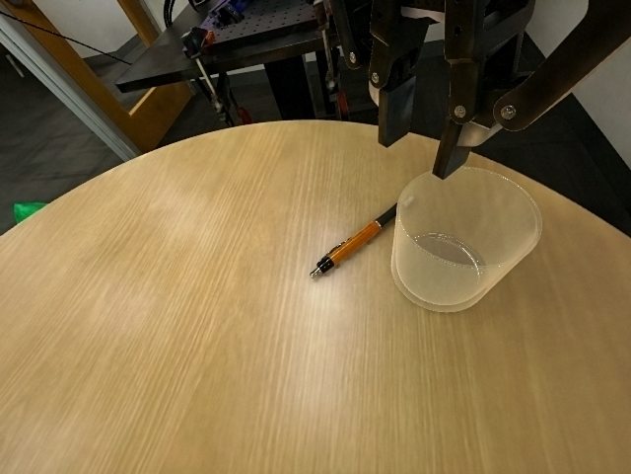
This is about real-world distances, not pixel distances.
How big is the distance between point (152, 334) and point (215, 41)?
1.563 ft

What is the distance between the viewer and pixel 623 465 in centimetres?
14.7

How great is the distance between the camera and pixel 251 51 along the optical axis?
412 millimetres

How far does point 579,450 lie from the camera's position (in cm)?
15.4

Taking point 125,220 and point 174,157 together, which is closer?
point 125,220

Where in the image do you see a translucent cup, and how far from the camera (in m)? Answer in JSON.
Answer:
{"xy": [456, 244], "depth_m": 0.236}

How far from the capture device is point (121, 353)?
25.0cm

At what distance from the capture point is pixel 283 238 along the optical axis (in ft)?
0.943

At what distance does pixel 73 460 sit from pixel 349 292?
26.9 centimetres

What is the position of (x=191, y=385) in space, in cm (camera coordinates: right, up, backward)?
(-10.9, -13.1, -22.0)

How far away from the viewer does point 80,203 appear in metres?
0.407

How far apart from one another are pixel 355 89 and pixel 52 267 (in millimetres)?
1952

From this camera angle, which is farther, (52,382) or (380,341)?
(52,382)

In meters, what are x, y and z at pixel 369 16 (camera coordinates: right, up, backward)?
(0.030, 0.123, -0.139)

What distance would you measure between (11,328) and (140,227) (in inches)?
6.92

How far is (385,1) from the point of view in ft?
0.333

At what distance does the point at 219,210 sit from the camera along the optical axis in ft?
1.094

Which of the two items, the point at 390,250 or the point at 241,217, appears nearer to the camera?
the point at 390,250
